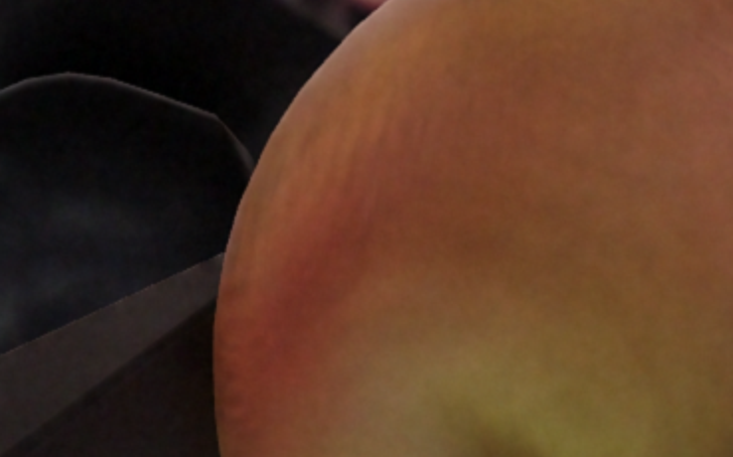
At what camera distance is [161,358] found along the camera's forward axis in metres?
0.087

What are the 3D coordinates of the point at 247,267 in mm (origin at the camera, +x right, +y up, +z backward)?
(-9, -3, -83)

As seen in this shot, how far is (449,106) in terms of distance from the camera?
73 millimetres

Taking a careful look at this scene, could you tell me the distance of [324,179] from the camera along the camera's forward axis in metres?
0.078

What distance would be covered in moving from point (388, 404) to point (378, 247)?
0.011m

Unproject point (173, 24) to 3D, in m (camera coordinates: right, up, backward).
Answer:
(-0.028, 0.030, -0.159)

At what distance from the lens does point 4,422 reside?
7.3 cm

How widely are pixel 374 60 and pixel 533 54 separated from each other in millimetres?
14

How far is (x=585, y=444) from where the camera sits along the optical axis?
0.067 metres

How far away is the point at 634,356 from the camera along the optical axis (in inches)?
2.50

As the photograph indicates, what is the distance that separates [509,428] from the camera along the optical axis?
0.073 m

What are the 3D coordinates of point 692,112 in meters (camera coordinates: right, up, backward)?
(0.021, 0.008, -0.067)

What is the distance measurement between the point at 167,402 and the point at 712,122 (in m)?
0.049

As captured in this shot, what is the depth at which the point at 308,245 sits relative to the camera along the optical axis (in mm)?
77

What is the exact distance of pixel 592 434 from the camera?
0.066m
